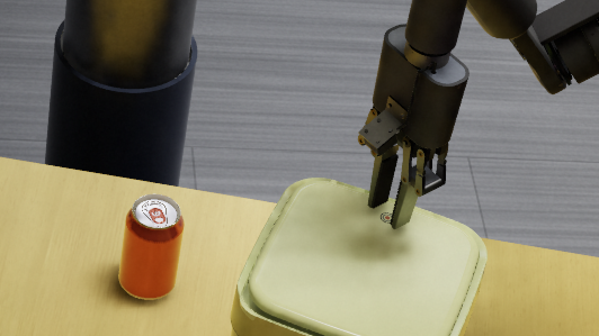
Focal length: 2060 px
How much distance separates the camera from the orange pop can at pixel (155, 261)? Give it in metres. Answer in JSON. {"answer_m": 2.25}
What's the 3D distance the orange pop can at pixel (155, 261) to pixel (99, 272)? Give it in metres. Answer in JSON. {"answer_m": 0.10}
What's the distance from my viewpoint to pixel (544, 67)? Give it in metres. Answer in JSON. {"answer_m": 2.03}
Along the camera's viewing axis, how much farther is pixel (25, 53) than pixel (127, 128)? Give it in metres. Answer in JSON. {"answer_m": 1.18}
